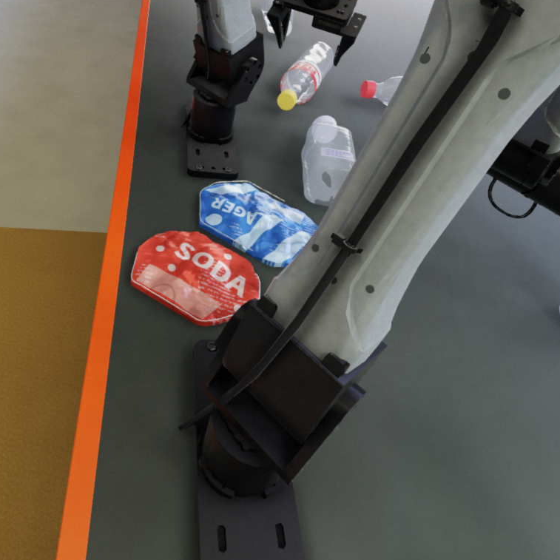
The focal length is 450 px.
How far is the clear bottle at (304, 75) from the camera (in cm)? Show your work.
True span ≈ 5.8 cm
Edges: (292, 65), (317, 87)
Span in pixels = √((317 − 292)² + (87 − 65)²) = 33 px
Distance from the camera = focal length × true span / span in pixels = 450 × 5.8 / 33 = 79.1 cm
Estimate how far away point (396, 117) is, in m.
0.194
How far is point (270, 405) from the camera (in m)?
0.259
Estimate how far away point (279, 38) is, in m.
0.753
